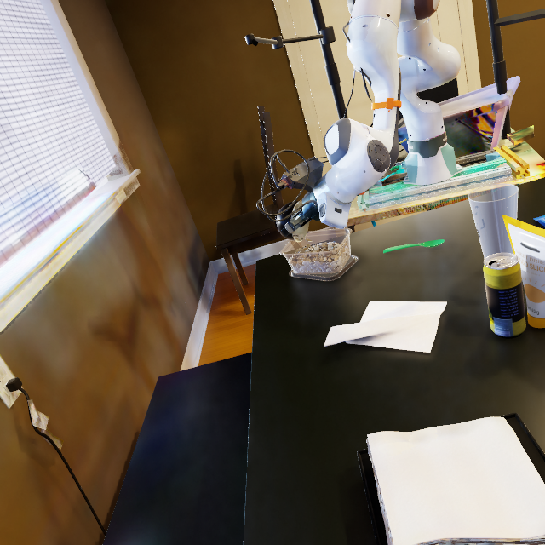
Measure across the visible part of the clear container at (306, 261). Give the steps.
True size ≈ 18.4 cm
Edges: (281, 254), (349, 249)
Apparent size = sqrt((349 - 281)^2 + (254 - 249)^2) = 68 px
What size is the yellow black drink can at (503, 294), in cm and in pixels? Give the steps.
True size ≈ 15.0 cm
Edges: (500, 253), (508, 338)
Apparent size = sqrt((508 - 500)^2 + (338 - 253)^2) = 85 px
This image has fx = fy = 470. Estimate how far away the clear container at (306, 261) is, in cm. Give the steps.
Depth = focal length * true size / apparent size = 470 * 18.4 / 68 = 127.2 cm
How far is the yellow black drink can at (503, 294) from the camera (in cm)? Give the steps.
Depth = focal length * true size / apparent size = 470 * 15.0 / 85 = 82.9 cm
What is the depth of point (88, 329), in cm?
155.2
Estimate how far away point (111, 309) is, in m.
1.743
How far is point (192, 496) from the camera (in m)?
1.109
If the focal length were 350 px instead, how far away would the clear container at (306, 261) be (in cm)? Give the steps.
Depth = focal length * true size / apparent size = 350 * 18.4 / 68 = 94.7 cm
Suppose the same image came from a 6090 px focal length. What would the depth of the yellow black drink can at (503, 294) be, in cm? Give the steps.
Depth = focal length * true size / apparent size = 6090 * 15.0 / 85 = 1074.7 cm
